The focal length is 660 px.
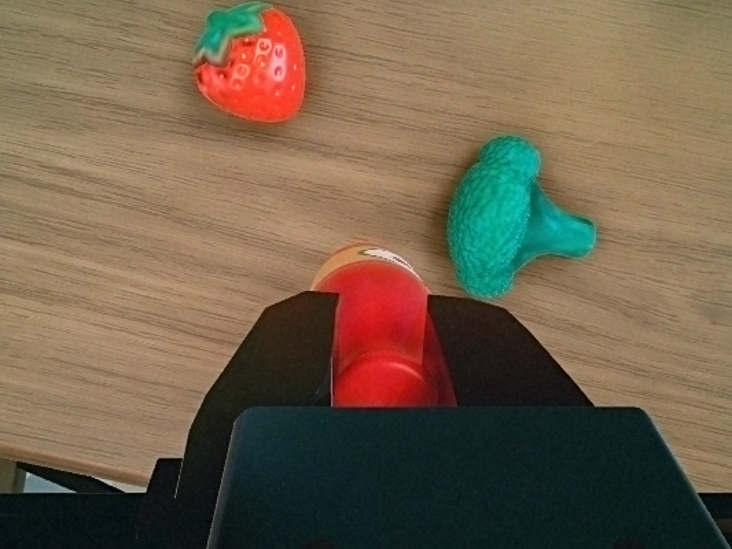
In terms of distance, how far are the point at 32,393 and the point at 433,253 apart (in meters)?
0.170

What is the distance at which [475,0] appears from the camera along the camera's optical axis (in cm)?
24.4

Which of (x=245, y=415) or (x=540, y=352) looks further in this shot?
(x=540, y=352)

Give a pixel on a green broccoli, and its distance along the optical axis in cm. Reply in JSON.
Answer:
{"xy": [493, 232], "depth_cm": 22.7}

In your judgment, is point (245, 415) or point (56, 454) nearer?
point (245, 415)

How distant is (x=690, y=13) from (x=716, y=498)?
0.221m

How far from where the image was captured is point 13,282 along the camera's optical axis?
0.257 metres

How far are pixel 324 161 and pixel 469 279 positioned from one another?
2.77 inches

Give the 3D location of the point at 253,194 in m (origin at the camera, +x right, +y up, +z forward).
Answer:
(-0.043, 0.031, 0.253)

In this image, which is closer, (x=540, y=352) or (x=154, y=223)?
(x=540, y=352)

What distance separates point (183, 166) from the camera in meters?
0.251

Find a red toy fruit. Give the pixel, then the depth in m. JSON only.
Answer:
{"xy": [267, 69], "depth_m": 0.210}

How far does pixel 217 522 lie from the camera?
0.035m

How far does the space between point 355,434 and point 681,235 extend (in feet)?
0.825

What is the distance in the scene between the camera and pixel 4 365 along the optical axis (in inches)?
10.30

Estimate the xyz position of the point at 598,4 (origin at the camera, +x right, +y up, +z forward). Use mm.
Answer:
(85, 99, 245)

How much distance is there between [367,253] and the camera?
0.165m

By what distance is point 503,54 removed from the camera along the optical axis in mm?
247

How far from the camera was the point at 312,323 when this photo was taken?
9.6 cm
